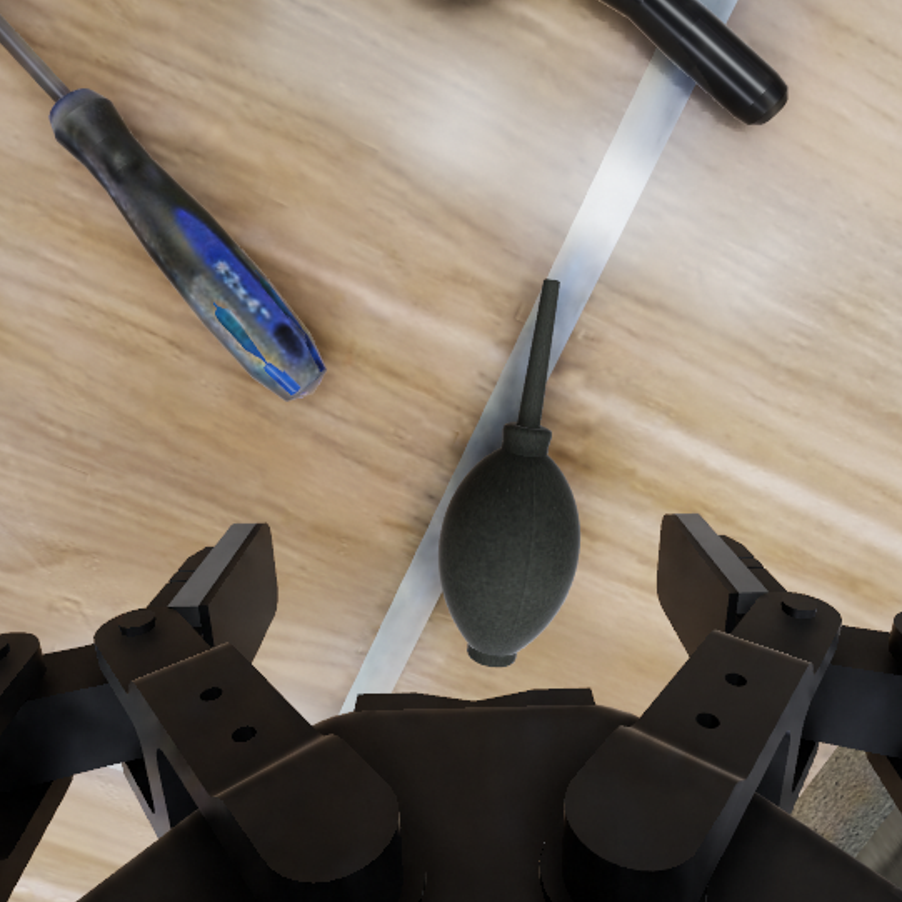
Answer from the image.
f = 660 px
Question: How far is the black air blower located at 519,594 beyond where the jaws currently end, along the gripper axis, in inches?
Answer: 2.6 inches more.

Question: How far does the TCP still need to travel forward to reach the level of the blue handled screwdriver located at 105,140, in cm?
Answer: About 10.1 centimetres.

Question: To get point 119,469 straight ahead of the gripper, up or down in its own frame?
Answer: It's down in the gripper's frame.

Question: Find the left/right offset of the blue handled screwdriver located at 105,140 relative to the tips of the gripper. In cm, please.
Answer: About 11.5 centimetres left, I think.

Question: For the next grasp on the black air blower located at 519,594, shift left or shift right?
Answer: That's right.

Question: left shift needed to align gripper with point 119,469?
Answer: yes

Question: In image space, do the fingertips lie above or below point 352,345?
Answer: In the 2D image, the fingertips are below point 352,345.

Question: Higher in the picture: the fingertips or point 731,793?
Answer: The fingertips are higher in the picture.

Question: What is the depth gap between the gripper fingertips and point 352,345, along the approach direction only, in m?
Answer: Close to 0.121 metres.

